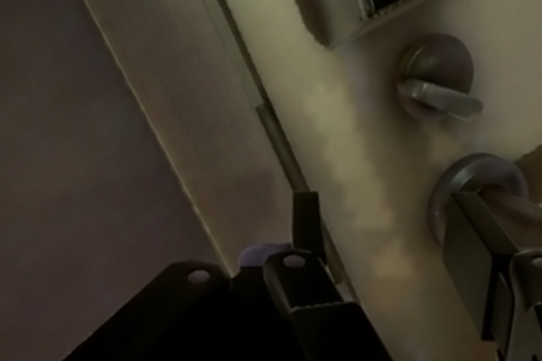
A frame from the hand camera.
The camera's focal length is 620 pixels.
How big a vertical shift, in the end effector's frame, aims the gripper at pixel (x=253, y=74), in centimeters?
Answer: 2.1 up
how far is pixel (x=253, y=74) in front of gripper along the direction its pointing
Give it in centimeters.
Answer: 9.2
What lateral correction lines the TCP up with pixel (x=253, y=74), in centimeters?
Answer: 3.8 to the left
